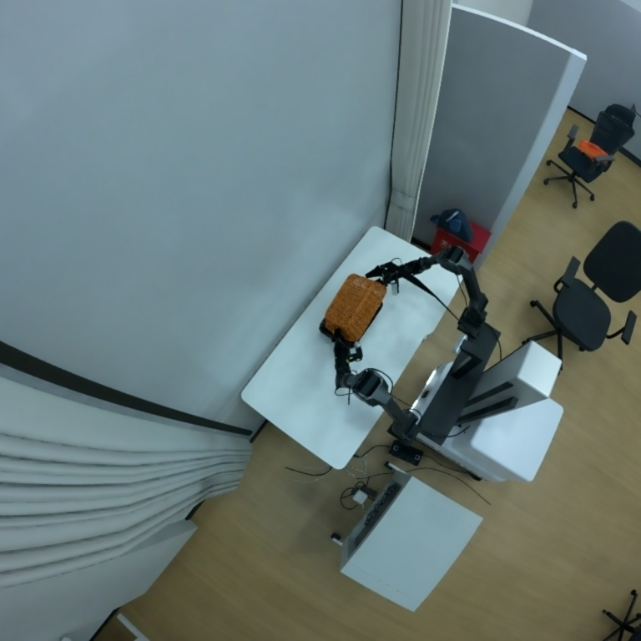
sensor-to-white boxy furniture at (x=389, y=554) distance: 128.9 centimeters
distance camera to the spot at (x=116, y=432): 75.1 centimeters
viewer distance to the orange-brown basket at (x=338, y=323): 140.0 centimeters
